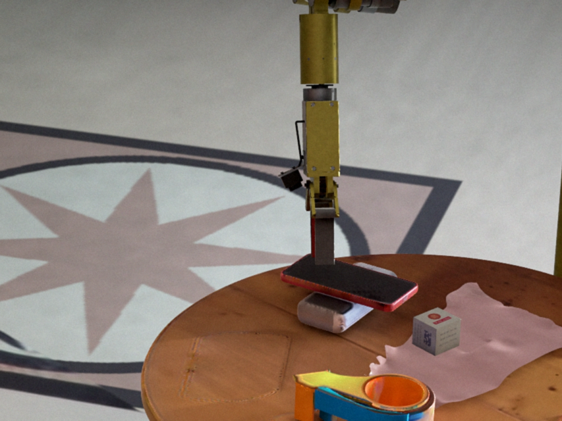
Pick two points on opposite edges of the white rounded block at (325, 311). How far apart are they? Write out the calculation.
Real size ≈ 7.7 cm
Endpoints: (298, 304), (357, 321)
Size in the image = √((357 − 298)² + (321 − 304)²) = 61 px
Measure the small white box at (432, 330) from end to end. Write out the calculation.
Real size ≈ 5.8 cm
Endpoints: (412, 330), (459, 332)
Size in the image = √((459 − 412)² + (332 − 330)²) = 47 px
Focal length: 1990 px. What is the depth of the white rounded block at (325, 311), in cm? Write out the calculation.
Distance from the camera = focal length × real size / size in the image = 1990 × 7.7 / 61 = 251.2 cm
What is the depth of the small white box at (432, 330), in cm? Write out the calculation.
Distance from the camera = focal length × real size / size in the image = 1990 × 5.8 / 47 = 245.6 cm
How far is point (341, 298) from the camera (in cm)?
252.3
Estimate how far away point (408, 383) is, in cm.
230.1
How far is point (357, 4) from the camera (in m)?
2.465
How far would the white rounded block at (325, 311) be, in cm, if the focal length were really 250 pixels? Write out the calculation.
Distance from the camera = focal length × real size / size in the image = 250 × 7.7 / 61 = 31.6 cm
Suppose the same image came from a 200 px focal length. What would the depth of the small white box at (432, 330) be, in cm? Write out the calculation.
Distance from the camera = focal length × real size / size in the image = 200 × 5.8 / 47 = 24.7 cm
